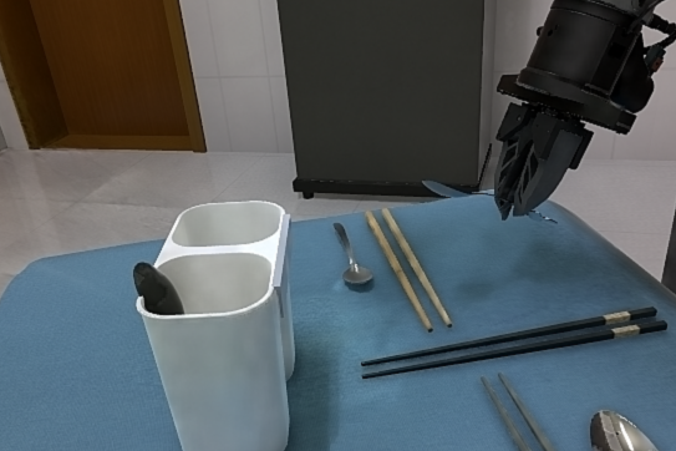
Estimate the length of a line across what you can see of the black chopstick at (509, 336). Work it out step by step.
Real size ~ 24.2 cm
Edges: (361, 364), (657, 310)
Apparent size = sqrt((657 - 361)**2 + (364 - 310)**2) = 301 px
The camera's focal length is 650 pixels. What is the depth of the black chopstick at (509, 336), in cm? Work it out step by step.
Distance = focal length * real size / apparent size = 650 * 24.2 / 301 = 52.3 cm
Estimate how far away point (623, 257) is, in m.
0.647
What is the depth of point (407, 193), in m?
2.028
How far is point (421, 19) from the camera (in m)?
1.761
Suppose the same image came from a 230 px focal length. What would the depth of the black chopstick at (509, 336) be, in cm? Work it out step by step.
Distance = focal length * real size / apparent size = 230 * 24.2 / 301 = 18.5 cm
